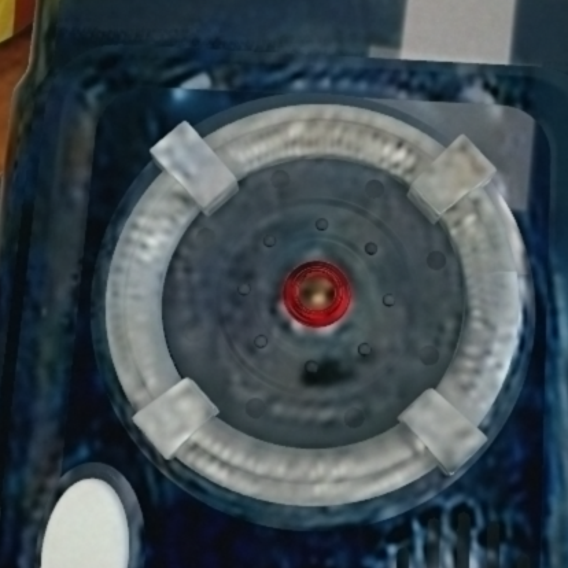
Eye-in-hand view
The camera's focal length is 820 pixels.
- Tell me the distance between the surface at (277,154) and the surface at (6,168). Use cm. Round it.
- About 6 cm.
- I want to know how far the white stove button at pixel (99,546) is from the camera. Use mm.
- About 155 mm.
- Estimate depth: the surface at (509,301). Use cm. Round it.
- About 16 cm.
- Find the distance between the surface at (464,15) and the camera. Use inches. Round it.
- About 7 in.
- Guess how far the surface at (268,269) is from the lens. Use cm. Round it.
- About 17 cm.
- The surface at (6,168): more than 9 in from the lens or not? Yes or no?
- No.
